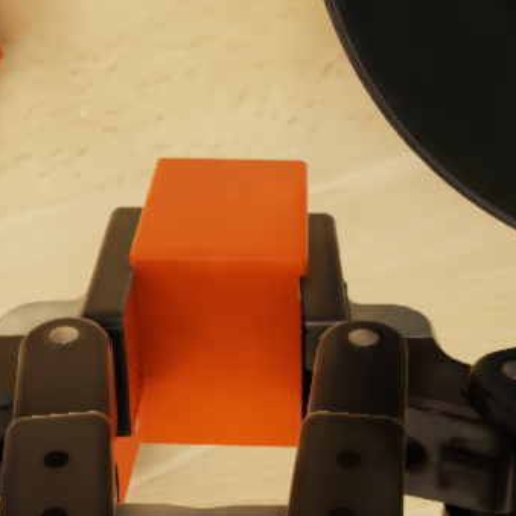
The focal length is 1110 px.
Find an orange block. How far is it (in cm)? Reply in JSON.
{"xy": [216, 230], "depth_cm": 17.5}
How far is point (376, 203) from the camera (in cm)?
29.7
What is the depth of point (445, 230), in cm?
29.9
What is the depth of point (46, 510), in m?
0.11
